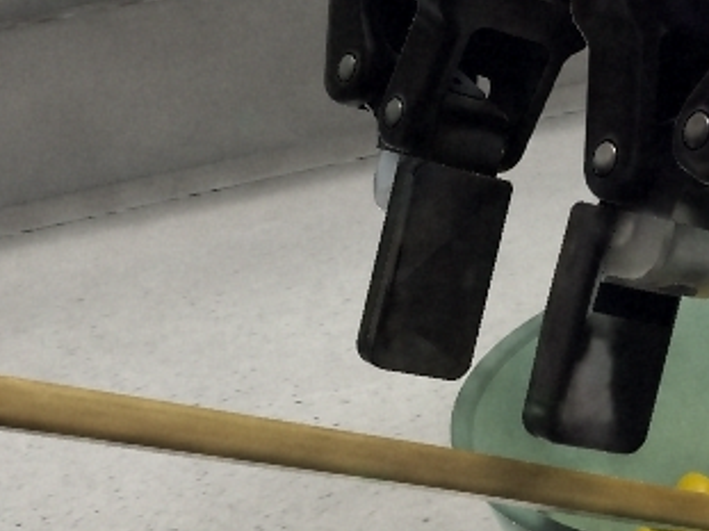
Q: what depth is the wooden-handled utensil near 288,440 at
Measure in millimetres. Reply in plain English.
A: In this image, the depth of the wooden-handled utensil near 288,440 is roughly 258 mm.
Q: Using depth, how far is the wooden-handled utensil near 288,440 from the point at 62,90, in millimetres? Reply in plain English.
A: In the real scene, the wooden-handled utensil near 288,440 and the point at 62,90 are separated by 644 mm, point to point.
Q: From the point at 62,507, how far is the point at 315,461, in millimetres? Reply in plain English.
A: The segment joining the point at 62,507 and the point at 315,461 has a length of 324 mm.
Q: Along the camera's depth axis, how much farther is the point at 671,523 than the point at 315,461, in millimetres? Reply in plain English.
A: The point at 671,523 sits deeper in the scene than the point at 315,461, by 43 mm.
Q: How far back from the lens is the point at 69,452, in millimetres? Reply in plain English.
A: Judging by eye, the point at 69,452 is 610 mm from the camera.
